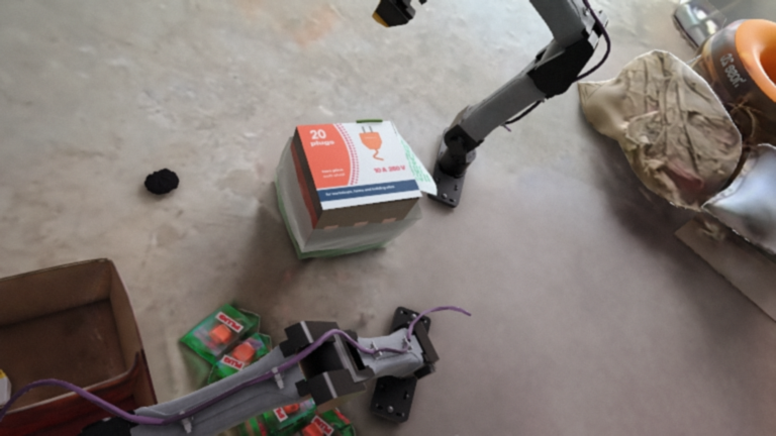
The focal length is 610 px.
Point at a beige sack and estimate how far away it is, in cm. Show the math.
Location: (681, 154)
Endpoints: (619, 71), (723, 186)
Size in pixels = sqrt((723 - 619)^2 + (186 - 71)^2) = 155 px
Actual size: about 38.3 cm
Distance from the camera = focal length * actual size / size in pixels = 610 * 38.3 / 155 = 150.7 cm
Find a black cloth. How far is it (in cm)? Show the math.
Location: (163, 179)
Endpoints: (145, 187), (177, 176)
Size in pixels = sqrt((177 - 145)^2 + (187 - 176)^2) = 34 px
Actual size: about 5.8 cm
Distance from the camera = focal length * actual size / size in pixels = 610 * 5.8 / 34 = 104.1 cm
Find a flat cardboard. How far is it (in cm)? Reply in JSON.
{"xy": [735, 267], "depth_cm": 147.5}
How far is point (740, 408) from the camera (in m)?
1.285
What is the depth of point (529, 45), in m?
1.631
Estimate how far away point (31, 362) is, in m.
0.898
